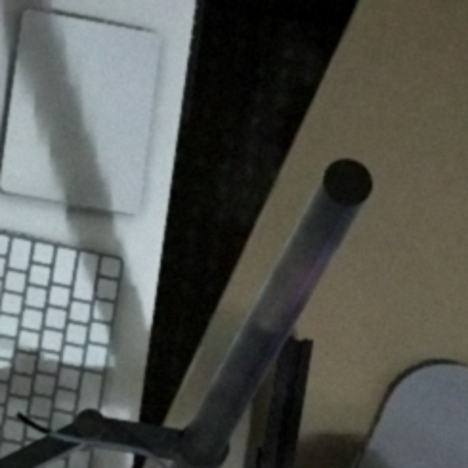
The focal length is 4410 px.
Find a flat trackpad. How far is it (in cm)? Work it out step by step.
Location: (58, 111)
Opposite edges: (9, 103), (149, 122)
Span in pixels = sqrt((149 - 9)^2 + (122 - 103)^2) = 141 px
Actual span ≈ 11.5 cm
Distance from the camera = focal length * actual span / span in pixels = 4410 * 11.5 / 141 = 359.7 cm
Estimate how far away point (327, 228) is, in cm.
286.8
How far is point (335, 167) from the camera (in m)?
2.83
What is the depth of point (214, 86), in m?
4.62
